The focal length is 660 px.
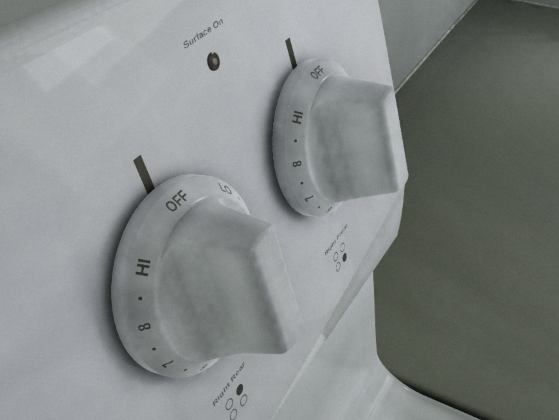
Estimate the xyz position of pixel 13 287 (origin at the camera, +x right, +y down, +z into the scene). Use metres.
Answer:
(-0.053, 0.015, 0.130)

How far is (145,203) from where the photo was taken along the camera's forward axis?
155 millimetres

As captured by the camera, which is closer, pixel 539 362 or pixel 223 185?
pixel 223 185

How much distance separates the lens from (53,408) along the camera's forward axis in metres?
0.141

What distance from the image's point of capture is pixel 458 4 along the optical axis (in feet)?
2.525

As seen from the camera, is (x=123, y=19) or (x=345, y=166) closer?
(x=123, y=19)

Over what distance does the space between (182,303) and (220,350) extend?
0.062ft

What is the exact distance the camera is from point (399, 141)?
207 mm

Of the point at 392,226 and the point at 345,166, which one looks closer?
the point at 345,166

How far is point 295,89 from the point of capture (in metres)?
0.200

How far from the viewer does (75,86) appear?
0.140 metres

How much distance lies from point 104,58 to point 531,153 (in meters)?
0.500

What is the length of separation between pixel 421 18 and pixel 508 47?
0.429ft

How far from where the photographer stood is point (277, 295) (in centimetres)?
15.5

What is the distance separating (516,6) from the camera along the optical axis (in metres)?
0.815

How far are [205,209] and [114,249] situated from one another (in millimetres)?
23

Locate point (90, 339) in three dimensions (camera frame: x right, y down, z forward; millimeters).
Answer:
(-43, 29, 148)
